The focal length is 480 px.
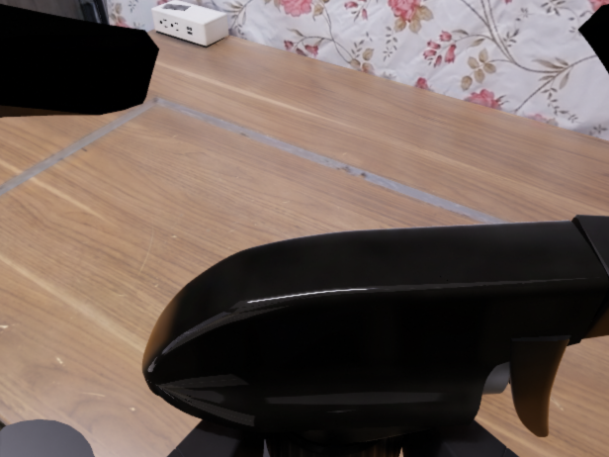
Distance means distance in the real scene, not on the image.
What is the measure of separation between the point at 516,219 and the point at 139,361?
1.513ft

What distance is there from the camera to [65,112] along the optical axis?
16 millimetres

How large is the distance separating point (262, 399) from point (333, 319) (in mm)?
21

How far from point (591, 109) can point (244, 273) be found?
79.7 centimetres

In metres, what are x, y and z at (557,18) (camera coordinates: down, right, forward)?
(-0.299, 0.359, 0.683)

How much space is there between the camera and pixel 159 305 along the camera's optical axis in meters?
0.497

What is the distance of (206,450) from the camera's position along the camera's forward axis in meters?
0.083

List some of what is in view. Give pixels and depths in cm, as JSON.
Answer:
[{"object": "white power strip box", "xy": [174, 22], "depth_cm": 94.6}]

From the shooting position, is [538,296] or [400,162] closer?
[538,296]

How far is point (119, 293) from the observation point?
507 millimetres

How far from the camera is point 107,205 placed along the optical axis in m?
0.607

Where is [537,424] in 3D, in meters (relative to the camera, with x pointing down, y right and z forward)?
(0.042, 0.050, 0.104)

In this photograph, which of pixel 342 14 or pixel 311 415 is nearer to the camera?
pixel 311 415

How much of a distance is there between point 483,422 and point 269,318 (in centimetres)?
40.3

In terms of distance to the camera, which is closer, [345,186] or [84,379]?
[84,379]

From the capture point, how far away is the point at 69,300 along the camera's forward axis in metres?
0.500

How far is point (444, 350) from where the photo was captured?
0.081 metres

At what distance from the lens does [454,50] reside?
2.562 feet
